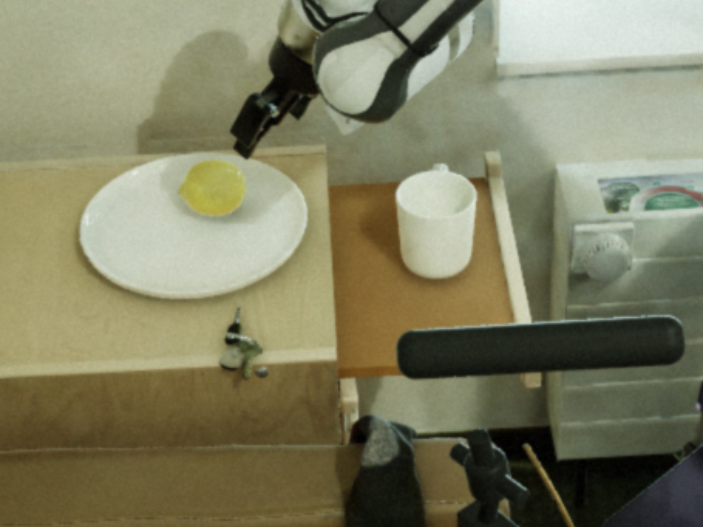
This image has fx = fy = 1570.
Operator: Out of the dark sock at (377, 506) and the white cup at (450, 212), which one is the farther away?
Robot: white cup
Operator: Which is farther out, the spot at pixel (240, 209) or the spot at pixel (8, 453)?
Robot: spot at pixel (240, 209)
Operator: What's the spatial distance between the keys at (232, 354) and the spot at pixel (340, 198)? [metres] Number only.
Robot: 0.35
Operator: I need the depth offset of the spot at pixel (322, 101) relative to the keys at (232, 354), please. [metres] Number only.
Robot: 0.38
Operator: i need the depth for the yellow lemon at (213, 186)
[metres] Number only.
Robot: 1.81
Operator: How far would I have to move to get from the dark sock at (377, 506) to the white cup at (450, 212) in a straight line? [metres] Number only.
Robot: 0.44
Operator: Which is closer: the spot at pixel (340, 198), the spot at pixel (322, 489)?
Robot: spot at pixel (322, 489)
